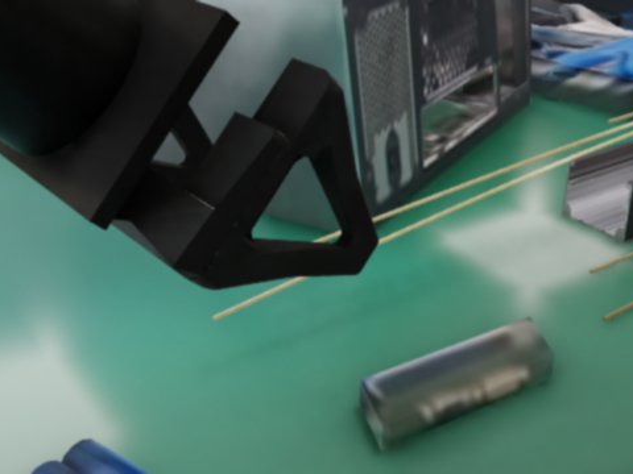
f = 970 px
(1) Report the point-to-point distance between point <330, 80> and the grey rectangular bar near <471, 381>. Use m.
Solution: It comes to 0.280 m.
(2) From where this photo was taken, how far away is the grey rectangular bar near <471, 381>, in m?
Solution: 0.504 m from the camera.
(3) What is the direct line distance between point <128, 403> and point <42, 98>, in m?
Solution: It's about 0.284 m.
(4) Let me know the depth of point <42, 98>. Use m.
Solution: About 0.257 m.
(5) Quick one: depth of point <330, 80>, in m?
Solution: 0.261 m, roughly.
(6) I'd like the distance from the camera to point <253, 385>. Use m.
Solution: Its depth is about 0.526 m.
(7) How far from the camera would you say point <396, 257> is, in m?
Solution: Close to 0.660 m.
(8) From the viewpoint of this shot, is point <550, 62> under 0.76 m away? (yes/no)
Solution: No.
